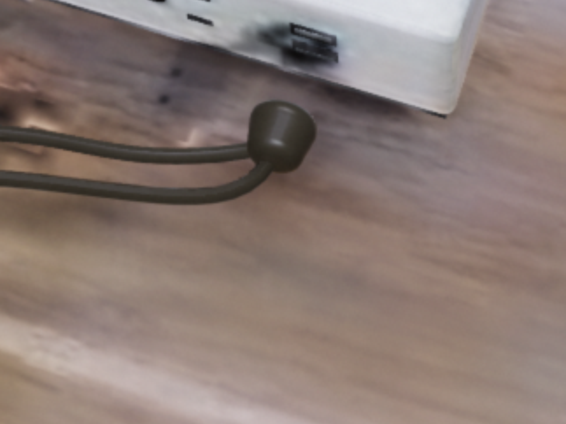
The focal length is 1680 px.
Operator: Checking: how far is the spot at x=403, y=328 from the spot at x=459, y=100? Measure in cm.
Robot: 7.1 cm
Operator: What distance is the spot at x=442, y=46 from the camera at? Measure in cm.
Robot: 43.7 cm
Operator: Could you tell me how far apart the spot at x=477, y=295 and the spot at x=442, y=46 really are? Measure in cm.
Robot: 6.9 cm
Operator: So how far away from us is the spot at x=477, y=123 in this picture? Measure in cm.
Robot: 47.5 cm
Operator: What depth does the camera see the spot at x=414, y=28 at? Measure in cm.
Robot: 43.6 cm
Operator: What distance is the spot at x=403, y=328 from the camera at? Measure in cm.
Robot: 45.2 cm
